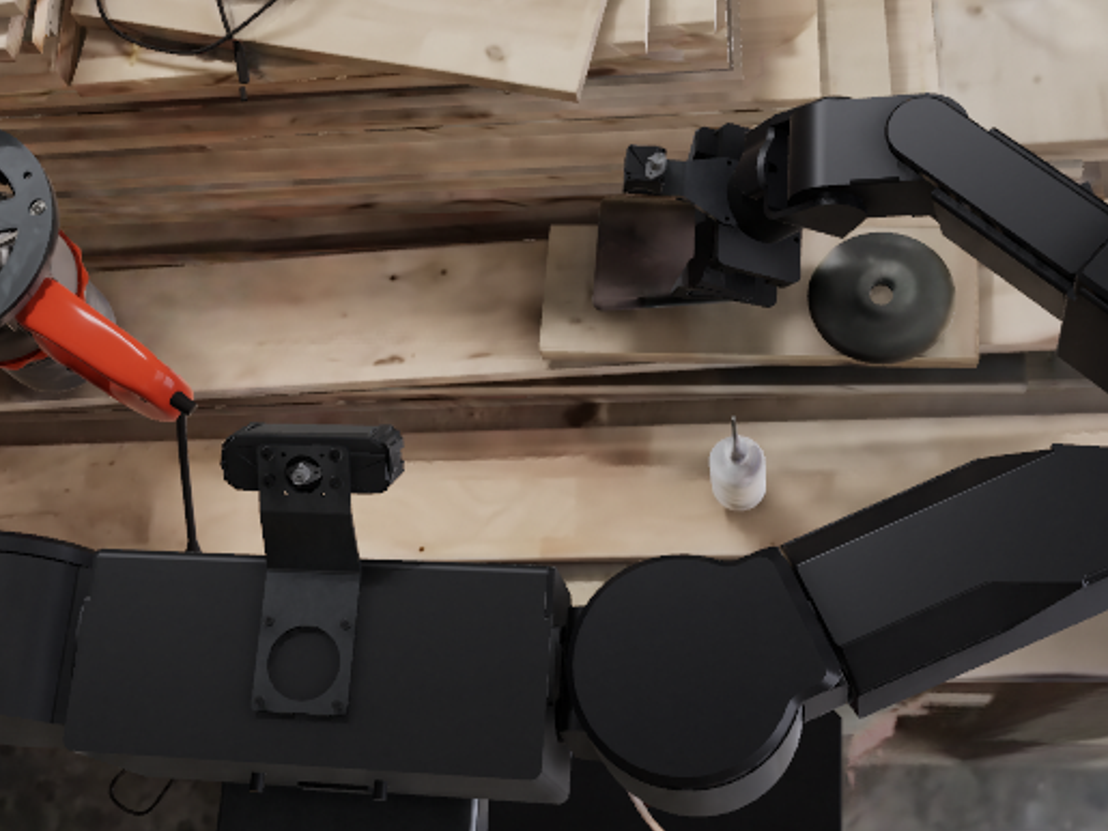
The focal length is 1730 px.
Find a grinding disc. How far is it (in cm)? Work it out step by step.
Pixel: (848, 315)
Opposite edges: (806, 298), (955, 298)
Size in the image = 955 - 806 = 149 px
Physical size ≈ 10.4 cm
Distance from the camera = focal length × physical size / size in the image = 1730 × 10.4 / 149 = 120.8 cm
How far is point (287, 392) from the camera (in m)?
1.352
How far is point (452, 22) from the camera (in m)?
1.179
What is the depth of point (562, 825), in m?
1.828
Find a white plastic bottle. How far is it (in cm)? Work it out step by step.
Pixel: (730, 468)
Opposite edges: (710, 463), (765, 463)
Size in the image = 765 - 710 = 55 px
Physical size ≈ 3.9 cm
Distance from the camera = focal length × physical size / size in the image = 1730 × 3.9 / 55 = 122.7 cm
